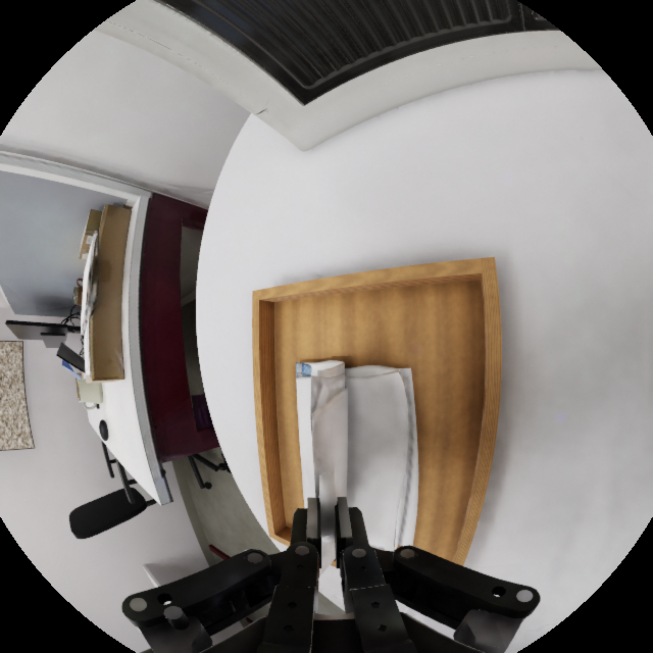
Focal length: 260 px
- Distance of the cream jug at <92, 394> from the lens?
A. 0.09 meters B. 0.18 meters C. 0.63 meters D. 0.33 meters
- C.
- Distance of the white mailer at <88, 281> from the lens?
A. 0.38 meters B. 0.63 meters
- A.
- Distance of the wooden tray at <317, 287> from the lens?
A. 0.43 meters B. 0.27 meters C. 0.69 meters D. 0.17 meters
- D.
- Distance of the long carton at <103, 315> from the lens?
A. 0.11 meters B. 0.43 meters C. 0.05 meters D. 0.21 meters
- B.
